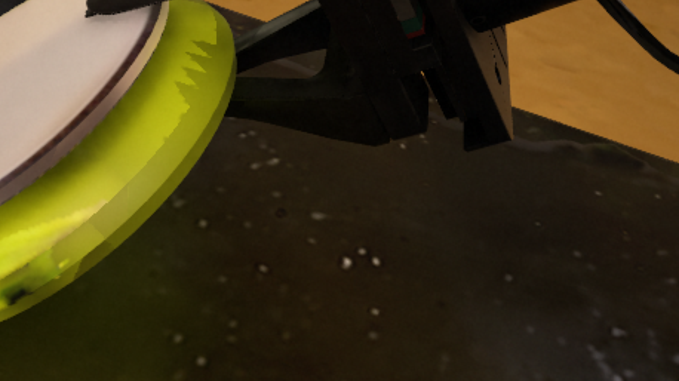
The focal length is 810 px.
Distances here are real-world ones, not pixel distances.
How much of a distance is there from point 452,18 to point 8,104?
0.119 metres

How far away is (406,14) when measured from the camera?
18.9cm

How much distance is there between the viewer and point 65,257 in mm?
188

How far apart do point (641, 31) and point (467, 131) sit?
6.1 cm

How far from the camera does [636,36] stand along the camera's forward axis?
172 mm

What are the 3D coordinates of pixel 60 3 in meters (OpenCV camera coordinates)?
(-0.088, -0.059, 0.253)

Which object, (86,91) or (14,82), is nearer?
(86,91)

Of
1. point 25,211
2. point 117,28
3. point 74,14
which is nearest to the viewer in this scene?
point 25,211

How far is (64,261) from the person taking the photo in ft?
0.619

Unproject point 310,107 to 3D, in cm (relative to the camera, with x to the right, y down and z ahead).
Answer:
(-0.8, -2.3, 21.9)

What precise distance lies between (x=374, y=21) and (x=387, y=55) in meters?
0.010

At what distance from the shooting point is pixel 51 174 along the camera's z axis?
0.644 feet

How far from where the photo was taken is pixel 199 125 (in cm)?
20.5

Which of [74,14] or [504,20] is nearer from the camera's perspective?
[504,20]

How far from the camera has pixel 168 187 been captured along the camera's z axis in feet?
0.652

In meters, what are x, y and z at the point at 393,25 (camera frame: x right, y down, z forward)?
(0.013, -0.039, 0.191)

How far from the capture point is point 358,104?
211 mm

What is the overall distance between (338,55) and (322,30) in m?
0.032

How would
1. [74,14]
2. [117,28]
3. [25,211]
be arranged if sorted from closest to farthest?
[25,211] → [117,28] → [74,14]

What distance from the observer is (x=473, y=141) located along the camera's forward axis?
218 mm

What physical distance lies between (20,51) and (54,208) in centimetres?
7.3

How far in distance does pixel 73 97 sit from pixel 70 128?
0.045ft

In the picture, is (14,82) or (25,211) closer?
(25,211)
